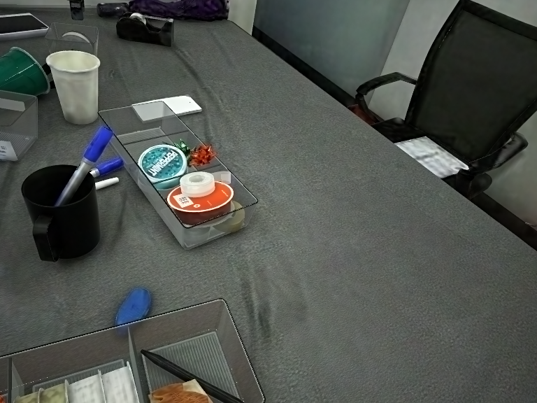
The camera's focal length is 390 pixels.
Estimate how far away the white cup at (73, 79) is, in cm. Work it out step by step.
Actual size: about 13.5 cm
Endpoints: (73, 50), (73, 122)
Apparent size = 122 - 50 = 72 px
Depth = focal length * actual size / apparent size = 390 * 13.5 / 72 = 73.1 cm
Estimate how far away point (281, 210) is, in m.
0.69
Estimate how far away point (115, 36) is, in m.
1.10
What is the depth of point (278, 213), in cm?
68.4
